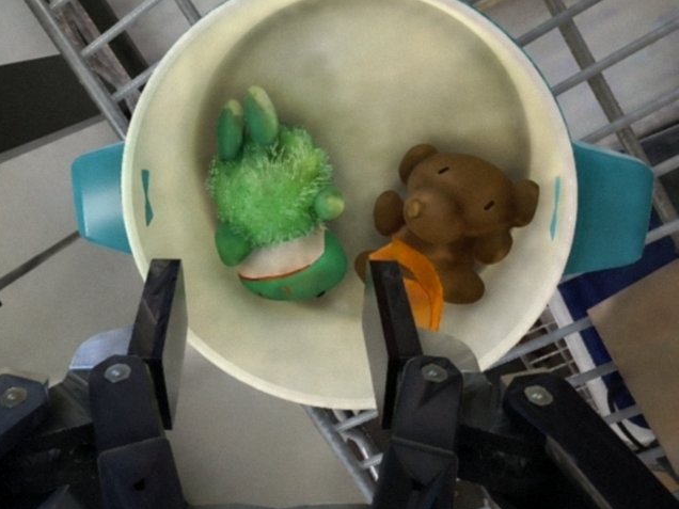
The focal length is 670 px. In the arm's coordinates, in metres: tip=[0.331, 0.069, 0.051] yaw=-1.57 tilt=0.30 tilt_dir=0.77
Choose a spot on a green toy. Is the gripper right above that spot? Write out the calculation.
Green toy: pixel (279, 195)
Spot straight below the gripper: (305, 225)
Gap right in the image ≈ -0.008 m
Gap up in the image ≈ 0.011 m
Image right, in the arm's axes = (cos(yaw), sin(yaw)) = (cos(-1.57), sin(-1.57)) = (0.001, -1.000)
Image up, in the arm's axes = (-sin(yaw), cos(yaw)) = (1.000, 0.001)
Move = gap right × image right + gap up × image up = -0.008 × (0.001, -1.000) + 0.011 × (1.000, 0.001) = (0.011, 0.008) m
Goal = tip + move = (0.331, 0.069) + (0.011, 0.008) = (0.342, 0.077) m
Length of the move = √(0.011² + 0.008²) = 0.014 m
Lined up (within 0.02 m)? 0.014 < 0.02, so yes
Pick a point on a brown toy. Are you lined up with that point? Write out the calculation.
Brown toy: pixel (473, 223)
Spot straight below the gripper: (305, 225)
Gap right in the image ≈ 0.053 m
Gap up in the image ≈ 0.005 m
Image right, in the arm's axes = (cos(yaw), sin(yaw)) = (cos(-1.57), sin(-1.57)) = (0.001, -1.000)
Image up, in the arm's axes = (-sin(yaw), cos(yaw)) = (1.000, 0.001)
Move = gap right × image right + gap up × image up = 0.053 × (0.001, -1.000) + 0.005 × (1.000, 0.001) = (0.005, -0.053) m
Goal = tip + move = (0.331, 0.069) + (0.005, -0.053) = (0.336, 0.016) m
Length of the move = √(0.005² + (-0.053)²) = 0.053 m
Lined up (within 0.02 m)? 0.053 ≥ 0.02, so no
